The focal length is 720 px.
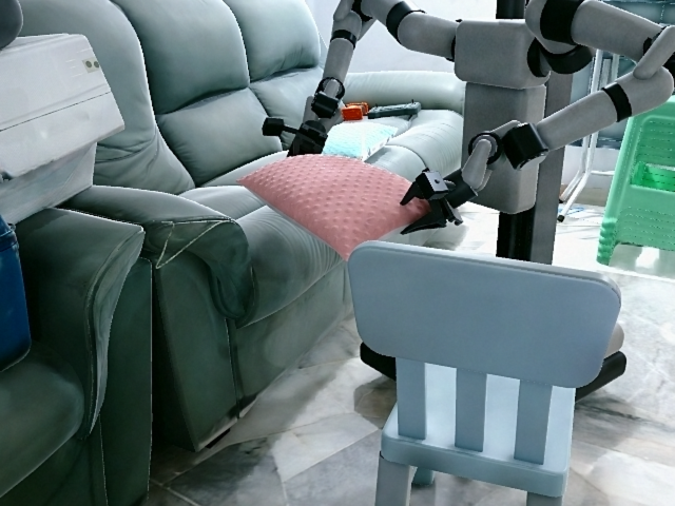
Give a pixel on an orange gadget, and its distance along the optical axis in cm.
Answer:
(352,115), 303.2 cm

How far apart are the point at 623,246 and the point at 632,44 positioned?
177.3 centimetres

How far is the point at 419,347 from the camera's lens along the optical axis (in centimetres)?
107.8

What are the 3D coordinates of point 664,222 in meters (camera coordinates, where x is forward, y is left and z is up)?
(2.520, -1.142, 0.105)

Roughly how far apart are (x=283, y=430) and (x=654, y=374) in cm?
100.9

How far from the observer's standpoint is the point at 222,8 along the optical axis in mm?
2489

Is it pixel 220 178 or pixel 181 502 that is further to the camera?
pixel 220 178

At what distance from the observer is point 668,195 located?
98.15 inches

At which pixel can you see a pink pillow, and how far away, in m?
(347, 202), 1.266 m

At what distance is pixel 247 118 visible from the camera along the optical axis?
249.2cm

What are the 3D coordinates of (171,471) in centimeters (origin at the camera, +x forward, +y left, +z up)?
(156.9, 36.1, -47.5)

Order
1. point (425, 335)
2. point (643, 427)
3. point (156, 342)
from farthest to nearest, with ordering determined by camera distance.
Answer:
point (643, 427) > point (156, 342) > point (425, 335)

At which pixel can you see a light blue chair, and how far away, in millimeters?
[498, 362], 1041 millimeters

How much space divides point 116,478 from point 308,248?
672 mm

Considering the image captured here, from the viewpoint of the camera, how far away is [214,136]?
7.610 ft

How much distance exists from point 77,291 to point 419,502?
0.81 m

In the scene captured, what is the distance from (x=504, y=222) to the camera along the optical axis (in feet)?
5.81

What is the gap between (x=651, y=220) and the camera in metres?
2.54

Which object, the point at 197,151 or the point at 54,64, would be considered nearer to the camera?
the point at 54,64

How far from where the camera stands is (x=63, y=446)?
3.855 feet
